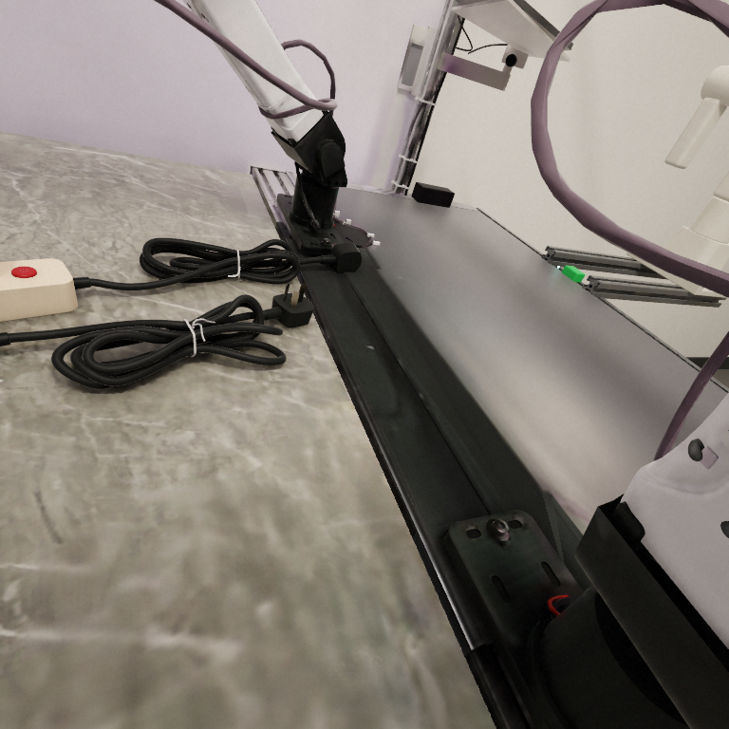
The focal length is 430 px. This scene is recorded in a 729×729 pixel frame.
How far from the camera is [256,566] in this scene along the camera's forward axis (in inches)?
9.61

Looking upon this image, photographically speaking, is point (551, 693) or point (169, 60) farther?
point (169, 60)

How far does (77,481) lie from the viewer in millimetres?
256

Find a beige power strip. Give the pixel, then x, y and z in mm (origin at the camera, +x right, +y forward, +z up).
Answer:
(30, 289), at (-266, 340, 60)

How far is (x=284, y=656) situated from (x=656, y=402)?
1.622 ft

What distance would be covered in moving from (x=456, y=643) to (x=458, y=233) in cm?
75.1

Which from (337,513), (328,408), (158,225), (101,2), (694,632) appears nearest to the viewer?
(694,632)

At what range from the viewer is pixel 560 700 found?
7.83 inches

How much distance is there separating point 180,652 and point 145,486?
99 millimetres

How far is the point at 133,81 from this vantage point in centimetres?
71.9

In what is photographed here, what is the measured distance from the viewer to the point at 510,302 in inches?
24.99

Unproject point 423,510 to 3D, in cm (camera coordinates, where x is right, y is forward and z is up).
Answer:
(4.1, 29.9, -10.2)

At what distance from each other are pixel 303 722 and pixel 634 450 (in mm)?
376

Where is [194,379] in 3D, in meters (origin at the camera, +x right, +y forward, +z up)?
(-0.139, 0.348, -0.012)

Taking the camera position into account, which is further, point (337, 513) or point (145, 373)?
point (145, 373)

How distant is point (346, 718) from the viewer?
0.200 meters

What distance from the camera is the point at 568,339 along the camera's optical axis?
0.584 m

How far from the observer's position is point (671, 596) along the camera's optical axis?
18.2 centimetres
